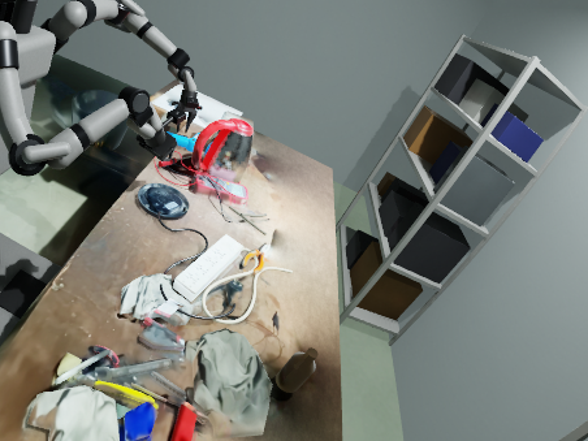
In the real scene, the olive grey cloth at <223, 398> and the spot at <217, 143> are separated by 0.82 metres, point to point.
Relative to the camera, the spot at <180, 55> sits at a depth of 1.19 metres.
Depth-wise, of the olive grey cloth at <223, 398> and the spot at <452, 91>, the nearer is the olive grey cloth at <223, 398>.
